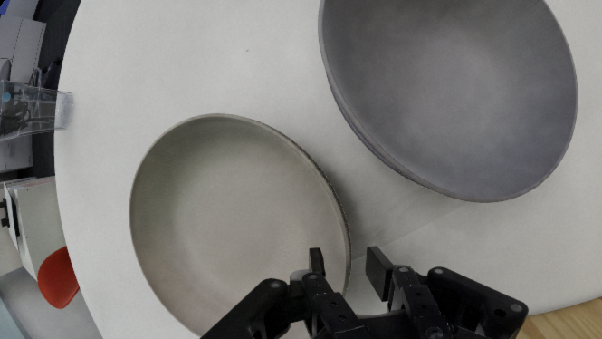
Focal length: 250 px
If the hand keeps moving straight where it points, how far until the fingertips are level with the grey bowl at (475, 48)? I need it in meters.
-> 0.007 meters
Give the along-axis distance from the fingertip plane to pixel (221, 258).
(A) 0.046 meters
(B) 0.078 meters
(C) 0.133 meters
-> (B)
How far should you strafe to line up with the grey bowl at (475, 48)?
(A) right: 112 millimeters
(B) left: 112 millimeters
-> (A)
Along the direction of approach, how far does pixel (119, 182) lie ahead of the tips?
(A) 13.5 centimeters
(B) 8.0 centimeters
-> (A)
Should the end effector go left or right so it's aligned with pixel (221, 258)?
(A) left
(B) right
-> (A)
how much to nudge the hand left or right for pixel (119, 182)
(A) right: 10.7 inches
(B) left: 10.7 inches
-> (B)
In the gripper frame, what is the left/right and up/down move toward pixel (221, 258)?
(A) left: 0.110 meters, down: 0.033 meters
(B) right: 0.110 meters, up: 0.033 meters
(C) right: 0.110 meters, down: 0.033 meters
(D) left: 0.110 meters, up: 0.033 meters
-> (A)
